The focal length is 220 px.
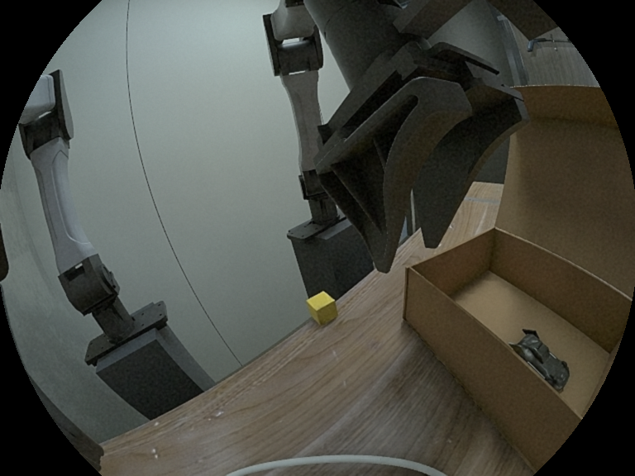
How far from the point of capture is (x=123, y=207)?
0.66m

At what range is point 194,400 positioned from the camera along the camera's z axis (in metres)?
0.15

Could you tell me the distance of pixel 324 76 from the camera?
1.20m

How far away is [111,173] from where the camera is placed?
0.59 metres

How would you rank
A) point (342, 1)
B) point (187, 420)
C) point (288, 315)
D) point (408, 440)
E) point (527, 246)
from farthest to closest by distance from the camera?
point (288, 315)
point (527, 246)
point (187, 420)
point (408, 440)
point (342, 1)

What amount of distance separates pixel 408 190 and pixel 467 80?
0.05 metres

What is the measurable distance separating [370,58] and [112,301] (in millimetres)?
431

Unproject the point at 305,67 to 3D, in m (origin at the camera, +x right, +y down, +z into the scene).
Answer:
(-0.021, -0.305, 0.313)

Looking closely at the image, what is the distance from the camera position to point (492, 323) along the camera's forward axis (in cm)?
15.8

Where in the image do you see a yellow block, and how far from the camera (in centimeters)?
(323,302), 23.1 centimeters

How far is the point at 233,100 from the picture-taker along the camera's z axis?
0.88 meters

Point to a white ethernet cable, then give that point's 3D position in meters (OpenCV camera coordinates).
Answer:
(312, 460), at (-0.003, 0.126, 0.079)

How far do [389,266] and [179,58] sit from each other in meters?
1.21

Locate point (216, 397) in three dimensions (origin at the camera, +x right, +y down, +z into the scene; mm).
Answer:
(-96, 152, 157)

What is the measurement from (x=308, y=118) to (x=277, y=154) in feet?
2.62

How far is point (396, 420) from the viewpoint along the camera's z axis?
0.379 feet

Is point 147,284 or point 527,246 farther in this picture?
point 147,284

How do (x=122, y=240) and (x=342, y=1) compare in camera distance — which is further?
(x=122, y=240)

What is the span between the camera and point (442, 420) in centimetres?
10.2
